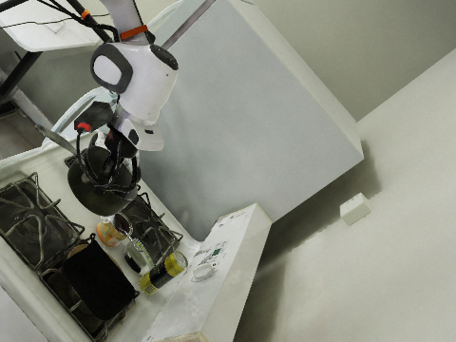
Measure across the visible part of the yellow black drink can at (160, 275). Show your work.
Physical span: about 15.8 cm
Opposite edges: (140, 291), (185, 256)
Span in pixels = sqrt((185 - 140)^2 + (291 - 256)^2) = 57 px
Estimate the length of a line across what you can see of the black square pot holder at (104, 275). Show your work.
Physical span: about 17.2 cm
Opposite edges: (77, 252), (121, 310)
Span in pixels = sqrt((121 - 77)^2 + (310 - 252)^2) = 73 px
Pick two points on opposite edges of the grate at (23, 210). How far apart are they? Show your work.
Physical span: about 21.8 cm
Opposite edges: (3, 187), (61, 253)
Span in pixels = sqrt((61 - 3)^2 + (253 - 187)^2) = 88 px
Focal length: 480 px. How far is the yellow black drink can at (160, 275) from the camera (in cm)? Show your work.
Distance = focal length * physical span / span in pixels = 480 * 15.8 / 57 = 133.1 cm
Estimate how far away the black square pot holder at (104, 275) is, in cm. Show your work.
Distance = focal length * physical span / span in pixels = 480 * 17.2 / 73 = 113.1 cm
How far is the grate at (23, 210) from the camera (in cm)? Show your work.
Distance = focal length * physical span / span in pixels = 480 * 21.8 / 88 = 118.9 cm
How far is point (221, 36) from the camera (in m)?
1.508
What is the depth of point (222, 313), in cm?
101.2
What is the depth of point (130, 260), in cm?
134.6
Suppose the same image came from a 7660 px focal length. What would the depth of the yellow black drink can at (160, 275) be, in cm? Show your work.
Distance = focal length * physical span / span in pixels = 7660 * 15.8 / 57 = 2123.3 cm
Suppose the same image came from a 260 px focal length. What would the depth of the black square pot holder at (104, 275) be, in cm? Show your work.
Distance = focal length * physical span / span in pixels = 260 * 17.2 / 73 = 61.3 cm
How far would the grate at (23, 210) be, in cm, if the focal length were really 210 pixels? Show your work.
Distance = focal length * physical span / span in pixels = 210 * 21.8 / 88 = 52.0 cm
